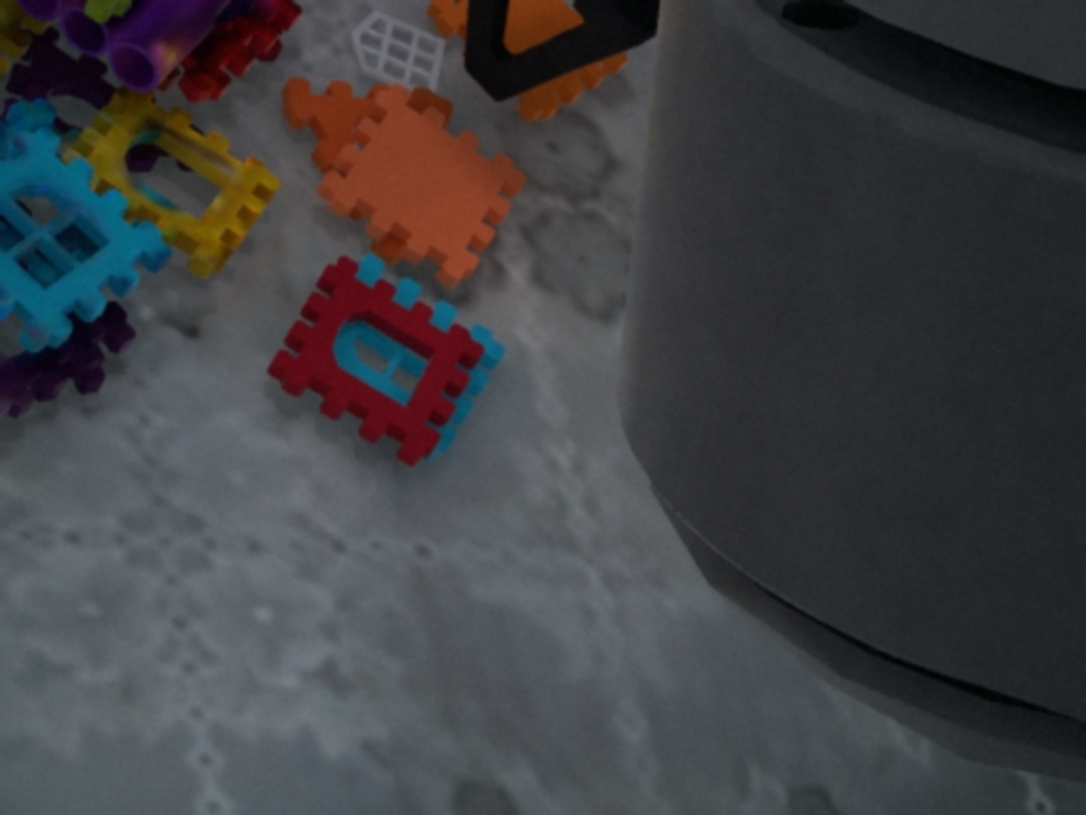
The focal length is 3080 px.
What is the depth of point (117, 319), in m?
0.755
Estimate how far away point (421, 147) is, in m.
0.828
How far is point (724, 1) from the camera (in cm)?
30.1
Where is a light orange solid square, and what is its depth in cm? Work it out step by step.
Pixel: (427, 187)
Edge pixels: (352, 138), (495, 233)
Size in the image = sqrt((495 - 352)**2 + (233 - 138)**2) = 172 px
Actual size ~ 4.6 cm
Distance from the camera = focal length * actual size / size in the image = 3080 * 4.6 / 172 = 82.4 cm
